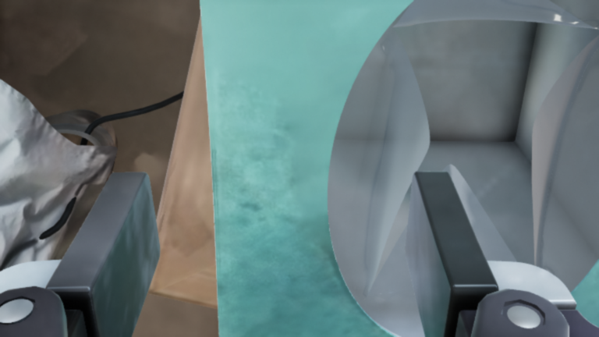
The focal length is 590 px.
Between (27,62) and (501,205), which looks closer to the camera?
(501,205)

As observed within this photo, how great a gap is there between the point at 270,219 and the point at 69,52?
2.753ft

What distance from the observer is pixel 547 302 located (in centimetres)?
8.0

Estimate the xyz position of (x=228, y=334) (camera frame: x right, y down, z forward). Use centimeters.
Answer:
(-1.7, 4.1, 14.4)

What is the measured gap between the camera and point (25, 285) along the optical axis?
0.295 ft

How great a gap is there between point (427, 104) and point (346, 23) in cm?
15.2

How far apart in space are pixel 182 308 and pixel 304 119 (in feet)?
3.482

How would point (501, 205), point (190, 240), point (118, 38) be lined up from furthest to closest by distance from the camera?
point (118, 38) → point (190, 240) → point (501, 205)

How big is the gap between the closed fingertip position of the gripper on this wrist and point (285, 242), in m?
0.010

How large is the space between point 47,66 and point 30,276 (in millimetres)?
880

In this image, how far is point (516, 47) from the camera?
0.240m

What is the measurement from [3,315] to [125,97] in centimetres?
87.4

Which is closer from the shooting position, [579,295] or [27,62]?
[579,295]

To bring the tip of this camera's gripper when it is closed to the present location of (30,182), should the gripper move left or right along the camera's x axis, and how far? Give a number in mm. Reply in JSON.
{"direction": "left", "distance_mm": 216}

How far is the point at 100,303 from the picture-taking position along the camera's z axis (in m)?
0.090

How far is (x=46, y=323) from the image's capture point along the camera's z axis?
0.076 m

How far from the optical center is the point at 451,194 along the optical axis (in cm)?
10.8

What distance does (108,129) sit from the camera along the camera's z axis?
31.22 inches

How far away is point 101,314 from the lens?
0.296ft

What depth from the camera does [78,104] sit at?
91.4 cm

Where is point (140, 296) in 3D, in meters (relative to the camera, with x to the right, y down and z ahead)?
(-0.030, 0.024, 0.111)

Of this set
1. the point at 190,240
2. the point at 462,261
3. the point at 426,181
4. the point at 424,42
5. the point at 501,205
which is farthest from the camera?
the point at 190,240

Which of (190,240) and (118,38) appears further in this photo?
(118,38)

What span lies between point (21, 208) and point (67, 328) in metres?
0.430

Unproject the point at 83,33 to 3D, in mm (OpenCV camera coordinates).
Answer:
(-318, -199, 860)

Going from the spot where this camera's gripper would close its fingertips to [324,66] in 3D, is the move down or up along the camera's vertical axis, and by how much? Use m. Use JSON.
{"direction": "up", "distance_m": 0.027}

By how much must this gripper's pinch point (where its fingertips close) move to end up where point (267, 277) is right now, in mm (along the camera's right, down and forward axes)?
(-4, 18, 10)
